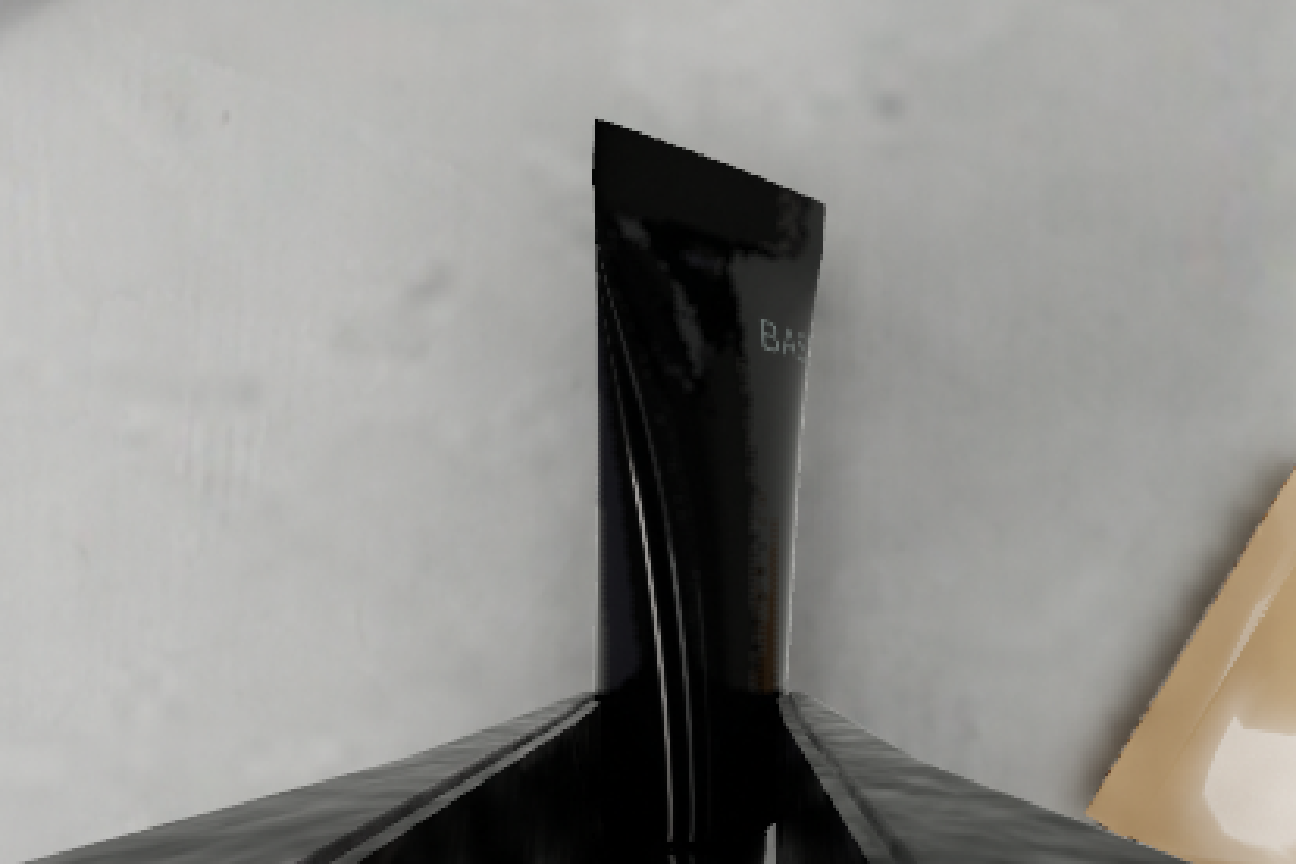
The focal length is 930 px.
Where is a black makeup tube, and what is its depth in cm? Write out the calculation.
Pixel: (674, 314)
Edges: (709, 157), (709, 841)
Span in the image = 841 - 157 = 684 px
Actual span ~ 6.2 cm
Depth = focal length * actual span / span in the image = 930 * 6.2 / 684 = 8.4 cm
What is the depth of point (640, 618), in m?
0.08
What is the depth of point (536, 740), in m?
0.06
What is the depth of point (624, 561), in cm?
8.0
